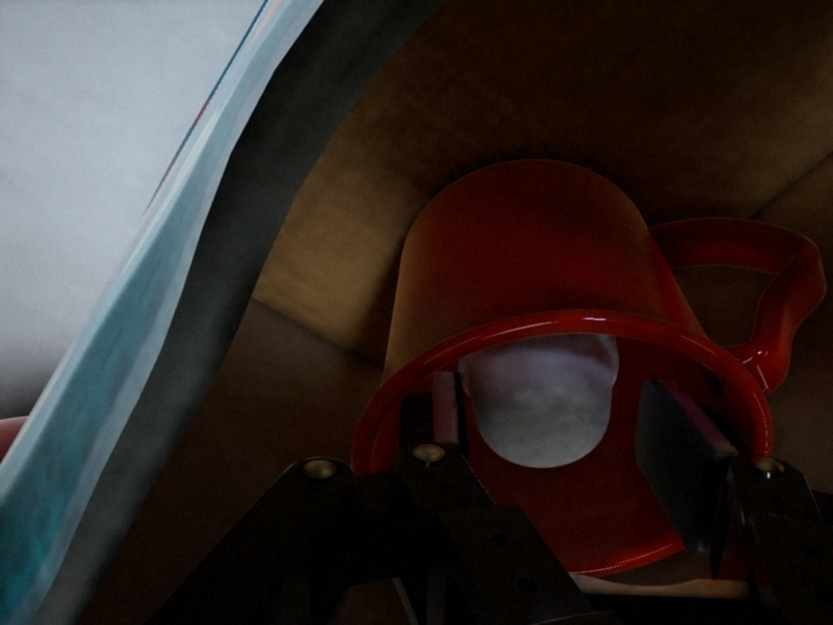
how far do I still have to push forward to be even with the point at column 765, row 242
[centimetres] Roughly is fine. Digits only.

1

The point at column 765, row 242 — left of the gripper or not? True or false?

False

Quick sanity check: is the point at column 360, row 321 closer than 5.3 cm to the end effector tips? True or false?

False

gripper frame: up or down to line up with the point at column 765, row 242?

up

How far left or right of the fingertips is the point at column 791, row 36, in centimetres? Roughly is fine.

6 right

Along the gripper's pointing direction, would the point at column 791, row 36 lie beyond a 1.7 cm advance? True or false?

True

